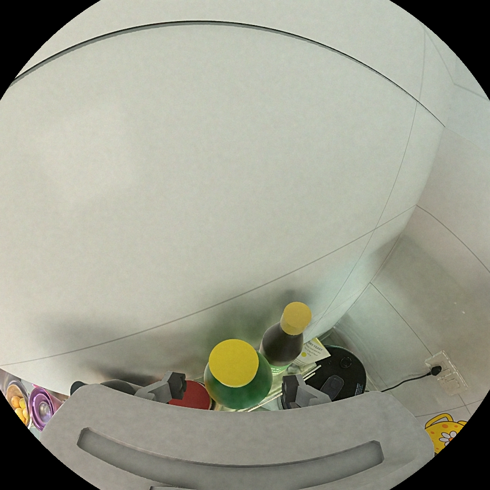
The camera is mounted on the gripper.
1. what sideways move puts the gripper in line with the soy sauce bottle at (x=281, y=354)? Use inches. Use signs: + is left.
-2.1
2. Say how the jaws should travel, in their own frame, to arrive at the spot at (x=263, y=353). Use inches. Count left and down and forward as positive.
-1.3, 1.3, 4.0
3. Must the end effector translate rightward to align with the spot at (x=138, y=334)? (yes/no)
No.
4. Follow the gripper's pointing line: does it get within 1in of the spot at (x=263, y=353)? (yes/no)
No.
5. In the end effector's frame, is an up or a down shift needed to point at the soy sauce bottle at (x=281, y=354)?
down
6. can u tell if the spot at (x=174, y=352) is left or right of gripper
left
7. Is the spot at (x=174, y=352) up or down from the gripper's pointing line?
down
